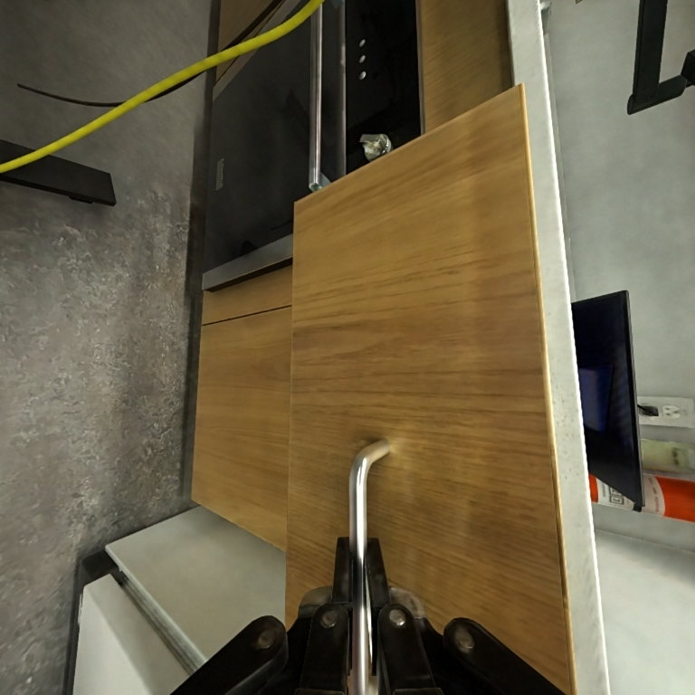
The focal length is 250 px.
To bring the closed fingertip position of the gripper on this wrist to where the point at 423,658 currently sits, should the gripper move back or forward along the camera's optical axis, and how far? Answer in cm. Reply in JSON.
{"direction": "back", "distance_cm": 5.3}

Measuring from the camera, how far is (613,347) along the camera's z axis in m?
0.43

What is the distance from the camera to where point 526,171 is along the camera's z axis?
0.11m

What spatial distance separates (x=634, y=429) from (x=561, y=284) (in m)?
0.35

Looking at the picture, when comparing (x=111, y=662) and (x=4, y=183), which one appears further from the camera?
(x=4, y=183)

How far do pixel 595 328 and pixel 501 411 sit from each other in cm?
53.4

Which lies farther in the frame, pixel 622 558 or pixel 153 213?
pixel 153 213

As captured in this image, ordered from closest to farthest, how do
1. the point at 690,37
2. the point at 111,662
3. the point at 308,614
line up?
the point at 308,614 → the point at 111,662 → the point at 690,37

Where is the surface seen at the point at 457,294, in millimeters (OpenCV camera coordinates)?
(55, -26, 125)

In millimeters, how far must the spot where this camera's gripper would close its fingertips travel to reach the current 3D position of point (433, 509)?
43

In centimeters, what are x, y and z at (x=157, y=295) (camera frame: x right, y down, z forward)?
(-53.8, -14.7, 71.1)

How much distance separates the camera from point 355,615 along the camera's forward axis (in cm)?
10.6

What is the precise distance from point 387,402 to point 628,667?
0.57m

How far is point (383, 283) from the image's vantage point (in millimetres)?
148

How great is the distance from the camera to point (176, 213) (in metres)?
0.77

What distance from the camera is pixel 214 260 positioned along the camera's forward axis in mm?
634

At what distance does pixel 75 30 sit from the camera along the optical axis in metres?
0.61

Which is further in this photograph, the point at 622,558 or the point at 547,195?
the point at 622,558

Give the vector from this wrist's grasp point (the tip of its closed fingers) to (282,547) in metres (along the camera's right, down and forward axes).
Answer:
(-0.122, 0.261, 0.335)

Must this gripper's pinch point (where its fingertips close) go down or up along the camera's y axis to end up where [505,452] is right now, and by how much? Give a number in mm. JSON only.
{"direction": "up", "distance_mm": 57}

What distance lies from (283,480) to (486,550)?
43.3cm

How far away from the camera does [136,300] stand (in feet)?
2.20

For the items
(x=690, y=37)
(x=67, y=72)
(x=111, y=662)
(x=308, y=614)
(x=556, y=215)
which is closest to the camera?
(x=308, y=614)

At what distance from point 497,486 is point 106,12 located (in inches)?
50.65

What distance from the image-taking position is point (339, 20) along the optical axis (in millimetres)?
451

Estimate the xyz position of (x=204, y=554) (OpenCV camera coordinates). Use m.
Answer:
(-0.316, 0.456, 0.555)

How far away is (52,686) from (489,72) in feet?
4.36
